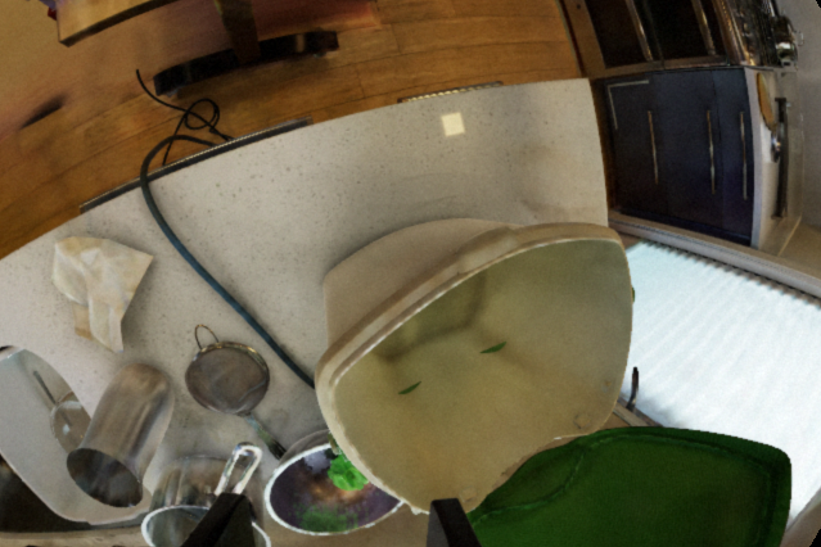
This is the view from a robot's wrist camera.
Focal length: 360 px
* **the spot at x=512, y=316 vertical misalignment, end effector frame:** up: 31 mm
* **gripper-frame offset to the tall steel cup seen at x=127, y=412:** left: 224 mm, then down: 62 mm, then forward: 209 mm
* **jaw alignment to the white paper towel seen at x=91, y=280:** left: 270 mm, then up: 68 mm
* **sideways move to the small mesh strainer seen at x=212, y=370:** left: 156 mm
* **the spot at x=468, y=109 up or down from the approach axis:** up
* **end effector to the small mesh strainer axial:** 283 mm
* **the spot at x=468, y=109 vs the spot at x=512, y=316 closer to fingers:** the spot at x=512, y=316
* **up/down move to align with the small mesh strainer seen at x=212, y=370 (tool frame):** down: 26 mm
